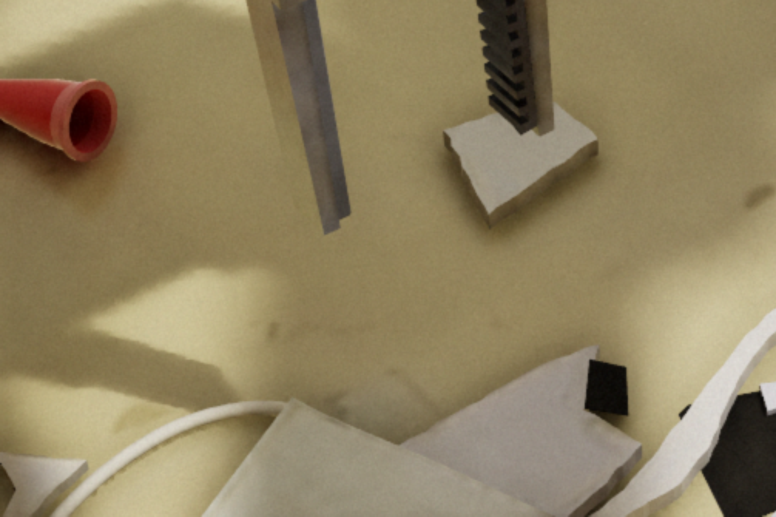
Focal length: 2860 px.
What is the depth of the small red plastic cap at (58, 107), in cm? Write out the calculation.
Physical span ≈ 1.6 cm
Edges: (58, 78), (58, 148)
Apparent span = 148 - 78 = 70 px
Distance = focal length · physical span / apparent span = 2860 · 1.6 / 70 = 65.4 cm
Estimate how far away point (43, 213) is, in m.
0.63
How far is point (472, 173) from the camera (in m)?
0.63
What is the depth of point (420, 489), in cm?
56.8
